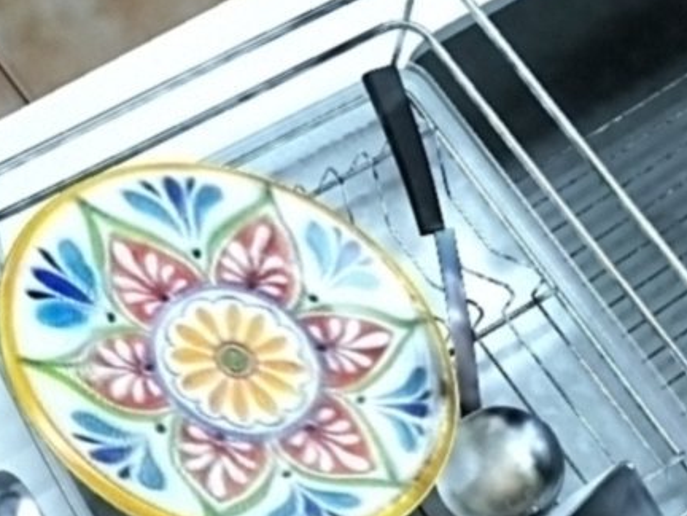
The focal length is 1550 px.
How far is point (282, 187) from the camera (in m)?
0.936
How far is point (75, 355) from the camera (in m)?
0.821
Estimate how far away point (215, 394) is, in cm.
84.9
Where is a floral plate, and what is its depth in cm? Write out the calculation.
Position in the image: (169, 314)
Endpoints: (9, 252), (443, 469)
Apparent size = sqrt((443 - 9)**2 + (469 - 252)**2) = 485 px
Physical size ~ 26.2 cm
Distance from the camera = focal length * physical size / apparent size = 1550 * 26.2 / 485 = 83.7 cm
